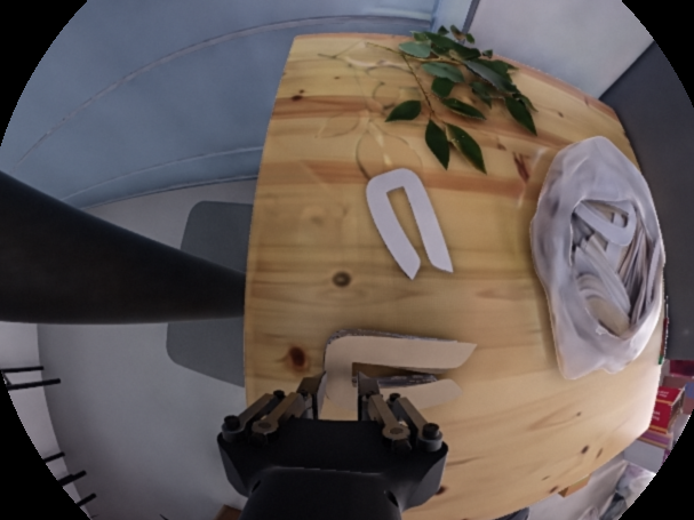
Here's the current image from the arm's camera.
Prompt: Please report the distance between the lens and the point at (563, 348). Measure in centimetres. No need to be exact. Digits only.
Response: 20

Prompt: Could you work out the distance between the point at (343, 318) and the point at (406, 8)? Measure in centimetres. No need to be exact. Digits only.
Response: 56

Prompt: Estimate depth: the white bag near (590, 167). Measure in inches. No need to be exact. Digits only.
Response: 7

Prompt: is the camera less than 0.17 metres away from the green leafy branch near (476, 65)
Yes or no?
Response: No.

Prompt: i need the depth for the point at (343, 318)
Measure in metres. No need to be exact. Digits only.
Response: 0.24

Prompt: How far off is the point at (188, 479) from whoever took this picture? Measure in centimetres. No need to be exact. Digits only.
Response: 79

